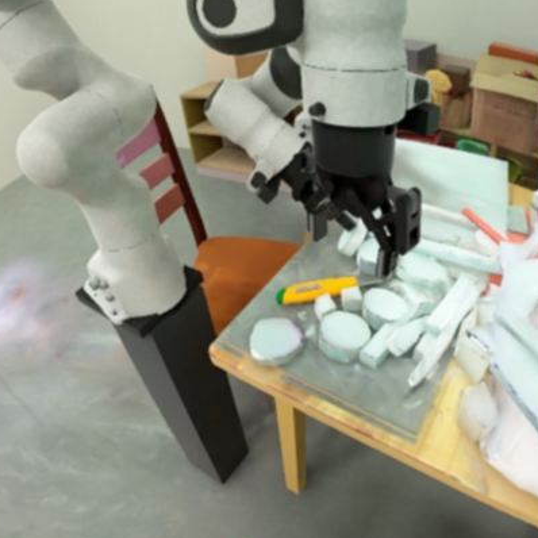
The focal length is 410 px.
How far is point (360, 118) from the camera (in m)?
0.281
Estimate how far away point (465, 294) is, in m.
0.612
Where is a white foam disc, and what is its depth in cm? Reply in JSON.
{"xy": [272, 344], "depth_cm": 63.0}
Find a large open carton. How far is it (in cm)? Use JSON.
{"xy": [510, 116], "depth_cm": 125.9}
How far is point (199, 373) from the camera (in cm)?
87.9
